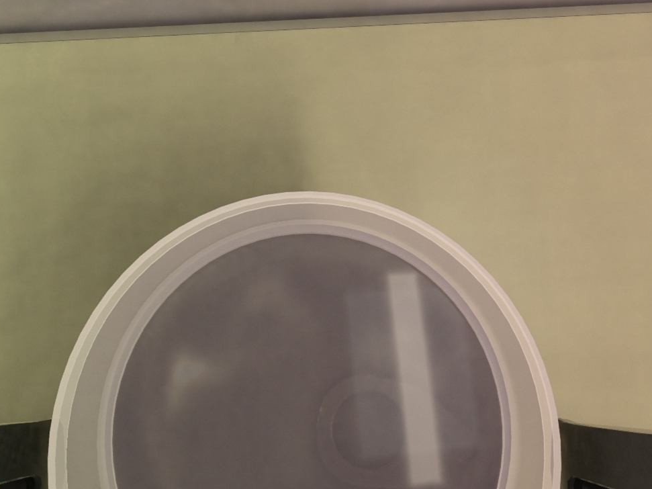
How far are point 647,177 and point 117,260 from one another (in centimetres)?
17.2

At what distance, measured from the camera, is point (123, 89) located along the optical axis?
162 mm

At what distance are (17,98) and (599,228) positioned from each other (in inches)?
7.71

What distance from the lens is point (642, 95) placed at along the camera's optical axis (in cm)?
16.1

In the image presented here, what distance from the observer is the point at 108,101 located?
0.161 meters

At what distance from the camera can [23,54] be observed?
0.164 m

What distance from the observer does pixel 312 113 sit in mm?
160

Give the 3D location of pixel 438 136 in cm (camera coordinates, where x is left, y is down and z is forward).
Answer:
(-3.7, -3.6, 15.8)

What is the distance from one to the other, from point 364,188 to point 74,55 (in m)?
0.109

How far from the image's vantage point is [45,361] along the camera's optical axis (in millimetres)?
145

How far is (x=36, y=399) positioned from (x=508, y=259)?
0.489ft

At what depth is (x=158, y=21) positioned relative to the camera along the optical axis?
16.6 centimetres

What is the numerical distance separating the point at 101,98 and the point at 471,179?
126mm

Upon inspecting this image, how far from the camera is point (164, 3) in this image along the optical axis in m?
0.157

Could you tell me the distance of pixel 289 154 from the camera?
0.515 ft

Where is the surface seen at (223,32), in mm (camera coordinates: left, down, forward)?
(36, -73, 165)

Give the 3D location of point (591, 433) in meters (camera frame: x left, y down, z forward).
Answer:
(-0.043, 0.031, 0.079)

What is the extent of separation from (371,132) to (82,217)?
3.83 inches
